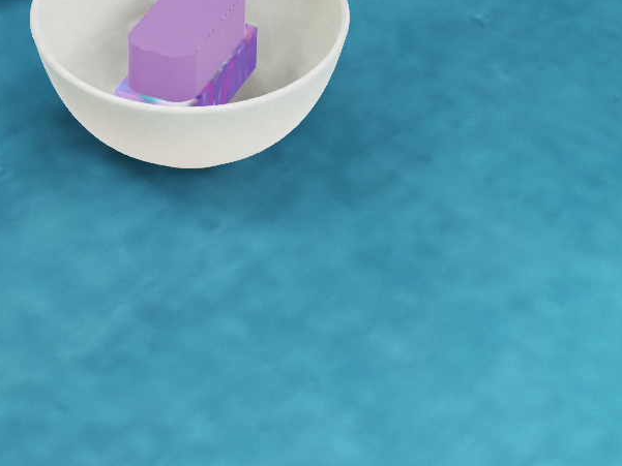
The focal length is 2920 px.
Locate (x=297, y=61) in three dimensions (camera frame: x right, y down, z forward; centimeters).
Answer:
(-0.5, -6.6, 111.7)

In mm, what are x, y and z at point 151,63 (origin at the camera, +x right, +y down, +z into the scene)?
(-58, -62, 1064)

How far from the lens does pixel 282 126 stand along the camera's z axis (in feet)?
3.500

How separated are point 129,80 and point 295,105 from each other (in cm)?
6.4

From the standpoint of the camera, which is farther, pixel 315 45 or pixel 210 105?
pixel 315 45

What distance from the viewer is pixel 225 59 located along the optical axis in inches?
43.04

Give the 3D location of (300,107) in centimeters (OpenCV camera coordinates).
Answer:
(-0.4, -4.6, 106.6)

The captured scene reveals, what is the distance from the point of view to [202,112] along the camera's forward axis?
1.039 meters

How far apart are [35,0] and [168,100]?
65mm

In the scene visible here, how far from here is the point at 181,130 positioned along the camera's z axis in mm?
1047

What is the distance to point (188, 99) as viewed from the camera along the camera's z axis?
1.072 meters

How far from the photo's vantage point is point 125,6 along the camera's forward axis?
1131 mm

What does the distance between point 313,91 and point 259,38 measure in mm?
73

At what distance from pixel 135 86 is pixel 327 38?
0.078 meters

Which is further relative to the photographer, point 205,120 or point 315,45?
point 315,45

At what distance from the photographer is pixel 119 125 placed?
1.054 meters

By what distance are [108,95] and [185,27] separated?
4.8 centimetres

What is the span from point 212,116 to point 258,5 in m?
0.103

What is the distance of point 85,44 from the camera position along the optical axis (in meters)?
1.117

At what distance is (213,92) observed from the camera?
1086 mm
